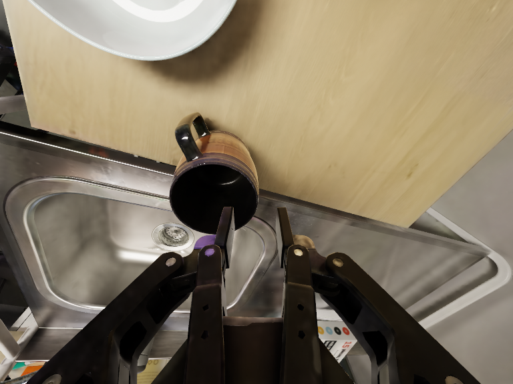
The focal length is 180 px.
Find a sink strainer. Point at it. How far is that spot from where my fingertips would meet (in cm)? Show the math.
Where the fingertips would meet: at (255, 217), depth ~ 14.2 cm
Sink strainer: at (178, 236), depth ~ 58.7 cm
Forward = object depth - fingertip depth = 58.7 - 14.2 = 44.5 cm
Right of the fingertips ~ -24.6 cm
Down from the fingertips ~ 12.2 cm
Straight-line distance = sqrt(forward**2 + right**2 + down**2) = sqrt(44.5**2 + (-24.6)**2 + 12.2**2) = 52.3 cm
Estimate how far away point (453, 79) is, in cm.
24.5
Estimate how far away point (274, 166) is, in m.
0.28
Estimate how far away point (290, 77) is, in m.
0.22
